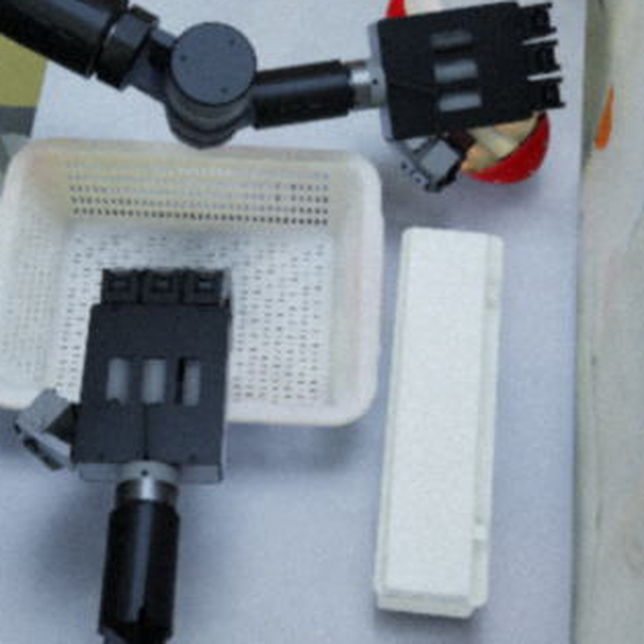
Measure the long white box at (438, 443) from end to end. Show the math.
Real span ≈ 34.3 cm
Opposite edges: (429, 612), (451, 230)
Span in the image = √((451 − 429)² + (612 − 230)²) = 383 px
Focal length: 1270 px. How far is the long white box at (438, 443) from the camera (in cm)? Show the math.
Distance from the camera = focal length × real span ÷ span in the image = 1270 × 34.3 ÷ 383 = 113.7 cm
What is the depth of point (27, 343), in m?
1.174
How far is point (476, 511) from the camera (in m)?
1.077
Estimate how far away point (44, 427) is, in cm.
91.2
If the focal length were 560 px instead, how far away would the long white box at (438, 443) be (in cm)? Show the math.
Distance from the camera = focal length × real span ÷ span in the image = 560 × 34.3 ÷ 383 = 50.2 cm
